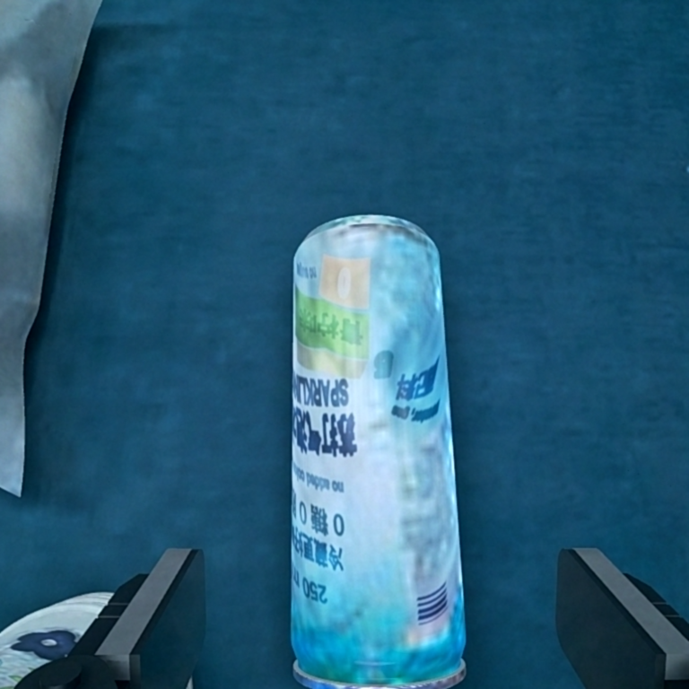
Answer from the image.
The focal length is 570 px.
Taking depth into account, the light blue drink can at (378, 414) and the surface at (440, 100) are 17.1 centimeters apart.
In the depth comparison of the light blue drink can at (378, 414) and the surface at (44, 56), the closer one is the light blue drink can at (378, 414).
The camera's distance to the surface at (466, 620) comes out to 20.6 centimeters.
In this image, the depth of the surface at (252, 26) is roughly 28.1 centimeters.
